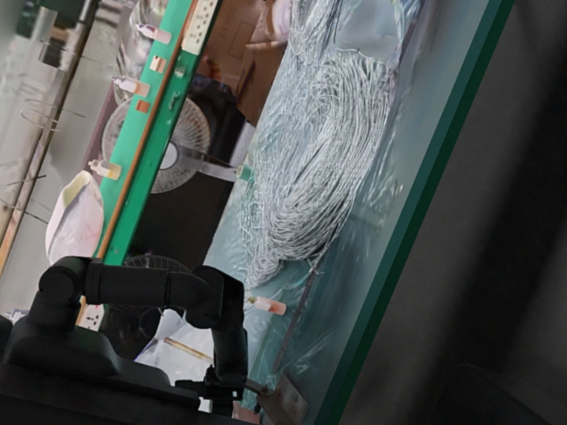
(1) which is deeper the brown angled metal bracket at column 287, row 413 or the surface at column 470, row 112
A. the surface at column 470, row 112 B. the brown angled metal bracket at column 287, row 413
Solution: A.
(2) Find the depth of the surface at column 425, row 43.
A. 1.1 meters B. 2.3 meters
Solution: B.
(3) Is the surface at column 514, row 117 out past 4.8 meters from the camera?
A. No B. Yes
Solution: A.
